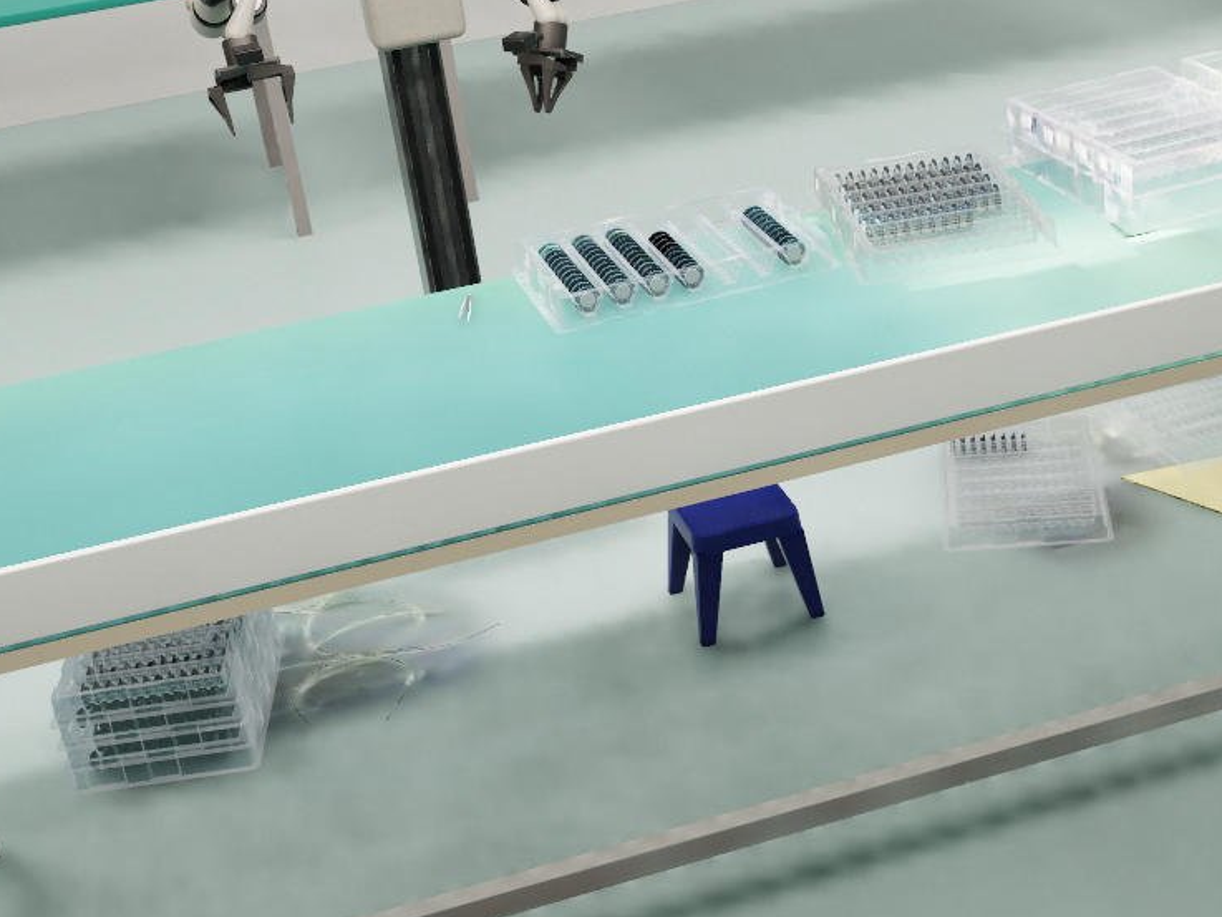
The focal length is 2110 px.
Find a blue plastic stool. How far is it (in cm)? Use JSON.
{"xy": [710, 528], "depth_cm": 358.3}
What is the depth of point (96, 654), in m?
3.49
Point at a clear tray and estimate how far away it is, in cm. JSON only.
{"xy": [732, 271], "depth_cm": 311.3}
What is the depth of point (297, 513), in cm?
243.9
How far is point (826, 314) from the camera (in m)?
3.01
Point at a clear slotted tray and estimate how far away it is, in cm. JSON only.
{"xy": [1005, 466], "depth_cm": 402.0}
